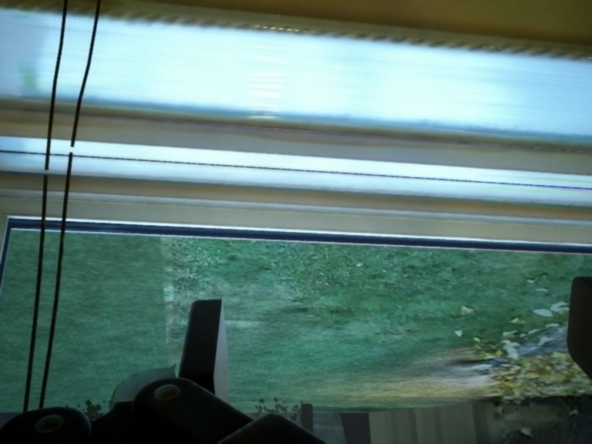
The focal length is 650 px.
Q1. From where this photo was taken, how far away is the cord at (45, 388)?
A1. 25.5 cm.

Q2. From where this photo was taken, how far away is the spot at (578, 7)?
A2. 39.6 cm.

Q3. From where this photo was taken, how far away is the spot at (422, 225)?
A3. 46.7 cm.

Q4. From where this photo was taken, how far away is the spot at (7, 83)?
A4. 36.4 cm.

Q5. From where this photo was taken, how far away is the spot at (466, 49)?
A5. 34.8 cm.

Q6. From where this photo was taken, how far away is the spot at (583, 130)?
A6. 42.3 cm.

